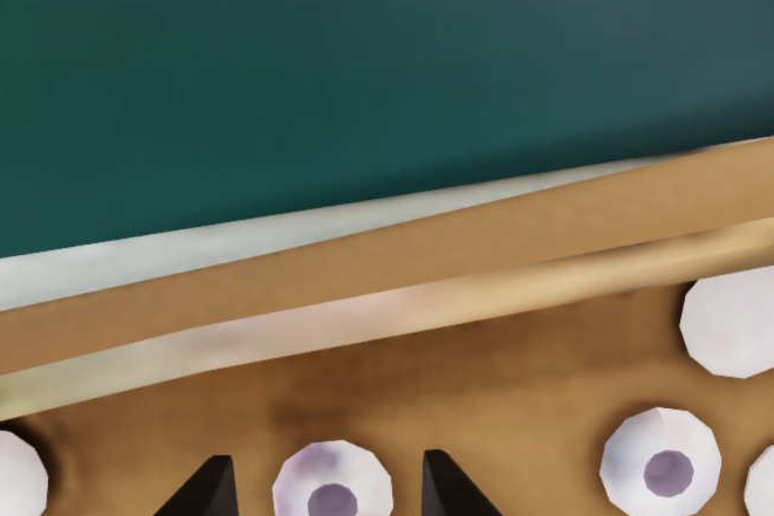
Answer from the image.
Query: What advance is still needed to bring the fingertips level with pixel column 687, row 160?
Result: Approximately 3 centimetres.
Query: Distance of the white cap at column 732, row 317 from the gripper fingertips?
Result: Approximately 7 centimetres.
Query: Pixel column 73, row 310 closer than 3 centimetres to the fingertips? Return a boolean.
Result: False
Query: lateral offset of pixel column 687, row 160 from the end effector's fingertips.
Result: Right by 6 centimetres.
Query: Is the fingertip distance to pixel column 431, row 391 shorter than 1 centimetre? Return a boolean.
Result: False
